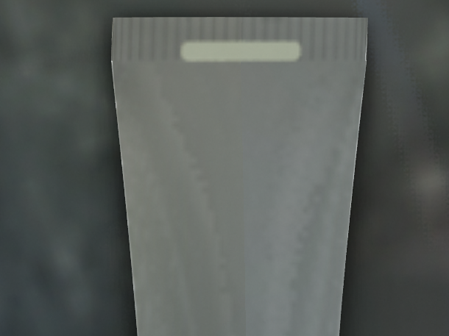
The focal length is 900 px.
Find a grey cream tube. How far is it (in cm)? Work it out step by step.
Position in the image: (214, 154)
Endpoints: (125, 208), (350, 208)
Apparent size = 350 − 125 = 225 px
True size ≈ 4.5 cm
Depth = focal length × true size ÷ apparent size = 900 × 4.5 ÷ 225 = 18.0 cm
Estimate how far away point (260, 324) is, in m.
0.17
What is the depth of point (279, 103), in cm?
18.2
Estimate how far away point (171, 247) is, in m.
0.18
